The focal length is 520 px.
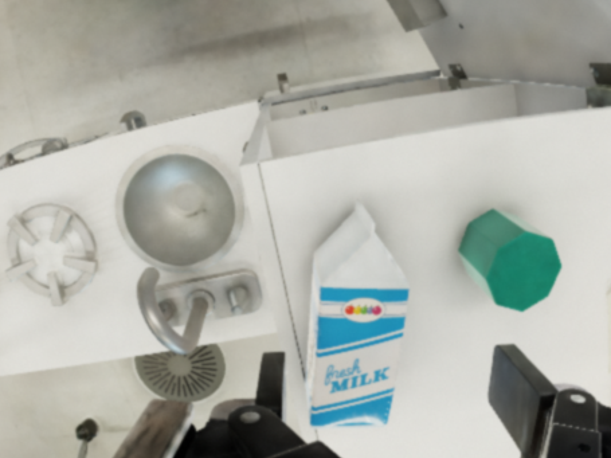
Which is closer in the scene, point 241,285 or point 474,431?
point 474,431

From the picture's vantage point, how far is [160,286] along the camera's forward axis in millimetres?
647

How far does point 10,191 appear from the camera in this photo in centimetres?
60.5

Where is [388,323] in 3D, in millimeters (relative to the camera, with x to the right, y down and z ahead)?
(37, 41, 222)

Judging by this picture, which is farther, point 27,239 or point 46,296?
point 46,296

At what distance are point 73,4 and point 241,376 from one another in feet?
3.07

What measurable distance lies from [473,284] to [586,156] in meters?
0.09

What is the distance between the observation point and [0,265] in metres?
0.63

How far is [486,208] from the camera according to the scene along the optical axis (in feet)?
0.83

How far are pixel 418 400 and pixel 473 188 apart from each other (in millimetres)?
126

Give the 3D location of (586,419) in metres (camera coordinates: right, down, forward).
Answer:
(0.067, 0.044, 0.104)

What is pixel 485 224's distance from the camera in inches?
9.50

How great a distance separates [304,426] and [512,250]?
0.504 ft

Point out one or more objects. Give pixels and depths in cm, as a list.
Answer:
- grey sink bowl (190, 198): 69.4 cm
- green octagonal block (517, 284): 22.2 cm
- grey flat panel (418, 74): 68.3 cm

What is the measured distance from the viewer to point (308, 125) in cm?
45.4

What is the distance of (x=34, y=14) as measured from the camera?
93.4cm

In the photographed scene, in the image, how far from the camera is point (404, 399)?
0.28 meters

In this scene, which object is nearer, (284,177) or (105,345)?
(284,177)
